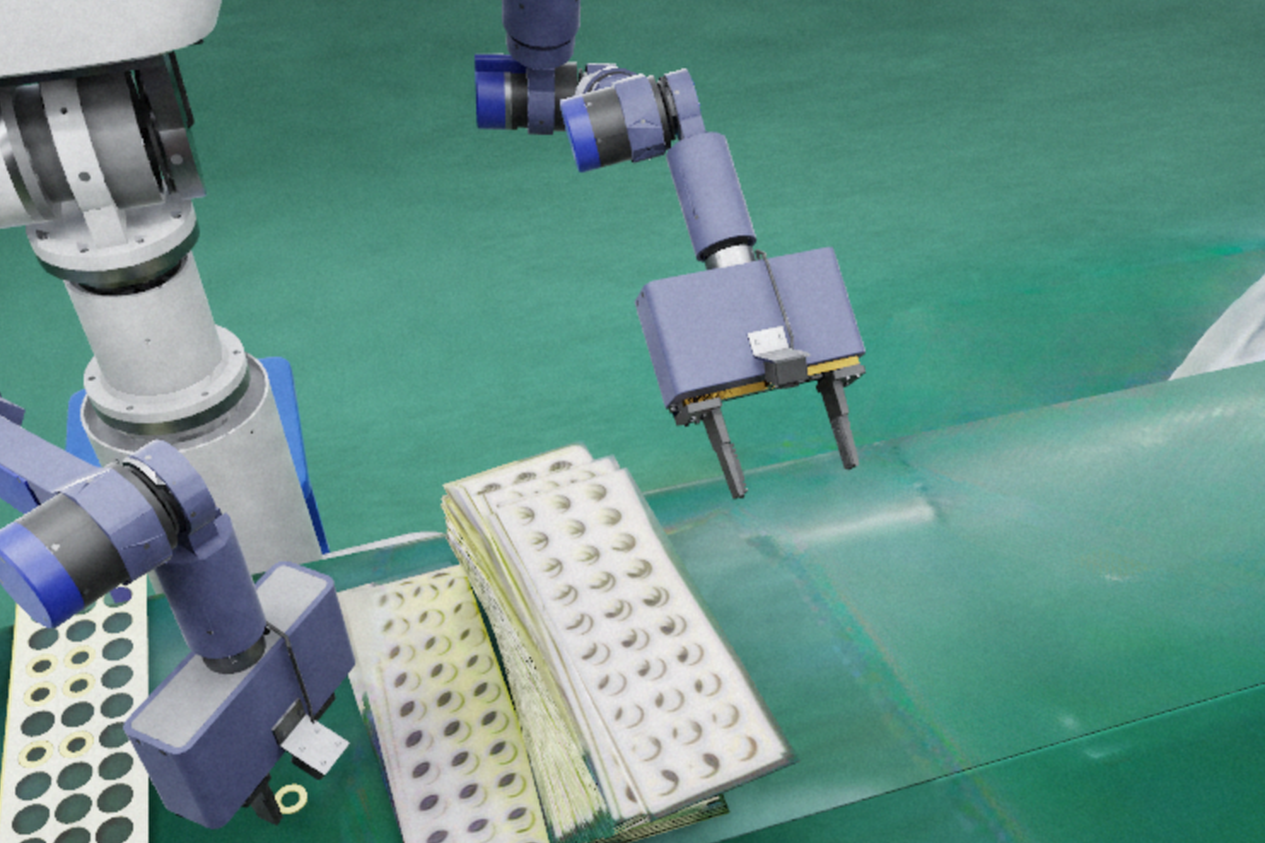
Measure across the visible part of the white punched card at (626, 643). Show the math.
Real span: about 10.5 cm
Edges: (575, 669), (706, 603)
Span in pixels = sqrt((706 - 575)^2 + (669 - 603)^2) = 147 px
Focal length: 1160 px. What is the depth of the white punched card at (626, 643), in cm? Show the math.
Distance = focal length * real span / span in pixels = 1160 * 10.5 / 147 = 82.9 cm
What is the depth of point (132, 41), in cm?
77.0
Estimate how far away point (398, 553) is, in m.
1.018
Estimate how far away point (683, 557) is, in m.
1.022
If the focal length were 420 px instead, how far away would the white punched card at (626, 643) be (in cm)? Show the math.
Distance = focal length * real span / span in pixels = 420 * 10.5 / 147 = 30.0 cm
